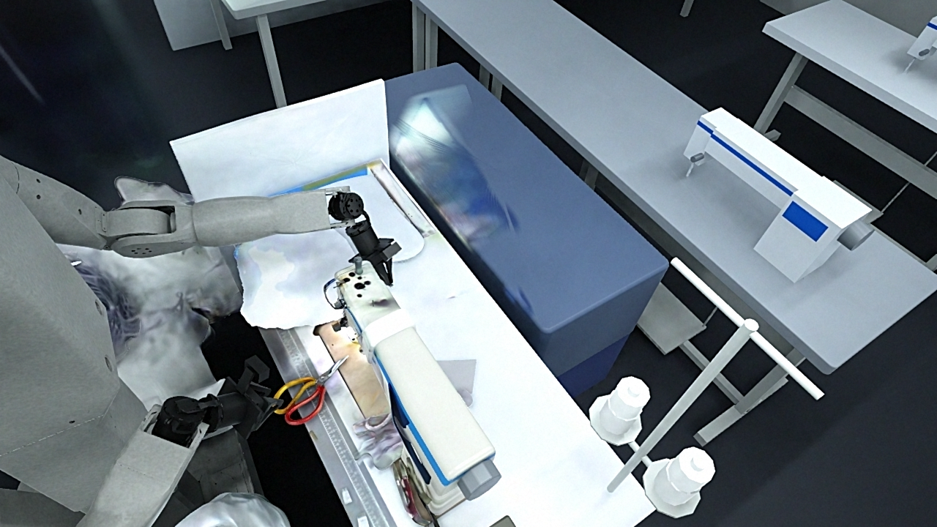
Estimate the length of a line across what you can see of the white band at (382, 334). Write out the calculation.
Real span ≈ 11.5 cm
Endpoints: (363, 349), (409, 314)
Apparent span = √((409 − 363)² + (349 − 314)²) = 58 px
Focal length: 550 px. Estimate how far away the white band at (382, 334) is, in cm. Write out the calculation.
Depth = focal length × real span / apparent span = 550 × 11.5 / 58 = 109.1 cm
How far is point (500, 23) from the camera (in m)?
2.271
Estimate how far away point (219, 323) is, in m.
2.152
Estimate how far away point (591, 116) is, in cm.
191.4
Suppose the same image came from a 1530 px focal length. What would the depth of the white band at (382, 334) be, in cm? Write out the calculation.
Depth = focal length × real span / apparent span = 1530 × 11.5 / 58 = 303.4 cm
